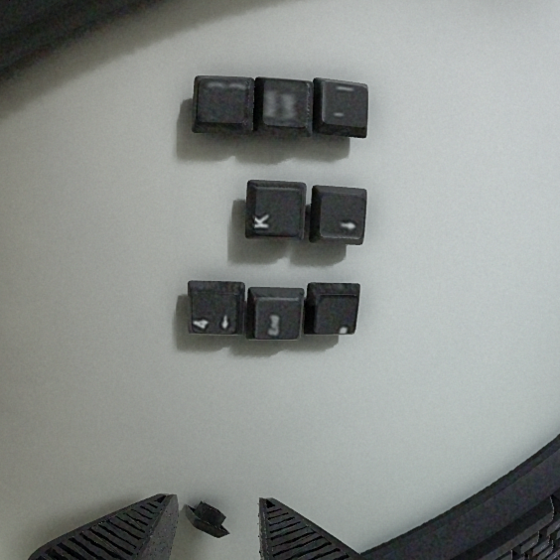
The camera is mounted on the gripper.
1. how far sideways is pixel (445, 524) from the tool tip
4 inches to the right
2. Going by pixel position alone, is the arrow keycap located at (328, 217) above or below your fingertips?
above
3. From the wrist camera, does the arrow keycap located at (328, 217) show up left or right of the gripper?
right
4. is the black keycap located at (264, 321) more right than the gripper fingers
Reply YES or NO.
YES
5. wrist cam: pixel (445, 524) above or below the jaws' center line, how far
2 inches down
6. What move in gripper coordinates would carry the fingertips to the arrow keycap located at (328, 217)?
1 inch to the right, 4 inches up, 1 inch forward
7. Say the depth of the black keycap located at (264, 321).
5 inches
